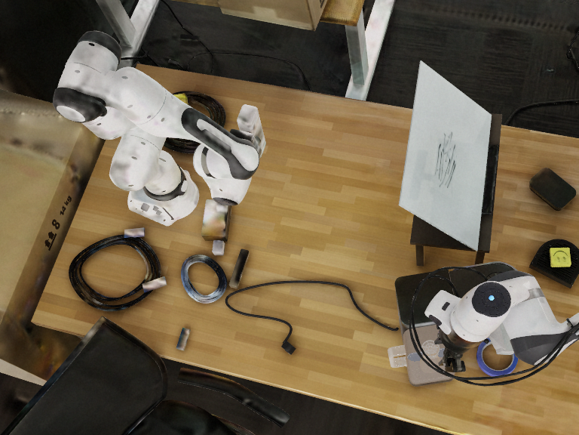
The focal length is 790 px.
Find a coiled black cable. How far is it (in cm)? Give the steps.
Location: (127, 234)
Opposite edges: (75, 291), (155, 255)
Size in the image = sqrt((155 - 75)^2 + (291 - 255)^2) = 88 px
Real size ≈ 26.2 cm
Distance = focal length * real size / size in the image = 790 * 26.2 / 88 = 235.2 cm
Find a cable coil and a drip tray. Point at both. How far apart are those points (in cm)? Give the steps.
Cable coil: pixel (208, 259), depth ≈ 230.1 cm
Drip tray: pixel (574, 250), depth ≈ 212.1 cm
Difference across the image ≈ 100.3 cm
Depth difference = 230.1 - 212.1 = 18.0 cm
Total distance = sqrt(difference across the image^2 + depth difference^2) = sqrt(100.3^2 + 18.0^2) = 101.9 cm
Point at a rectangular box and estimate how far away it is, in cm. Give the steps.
Location: (217, 215)
Opposite edges: (203, 219), (229, 223)
Size in the image = sqrt((229 - 203)^2 + (223 - 219)^2) = 26 px
Real size ≈ 7.7 cm
Distance = focal length * real size / size in the image = 790 * 7.7 / 26 = 234.0 cm
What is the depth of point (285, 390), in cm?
287.2
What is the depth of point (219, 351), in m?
2.200
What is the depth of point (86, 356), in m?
2.072
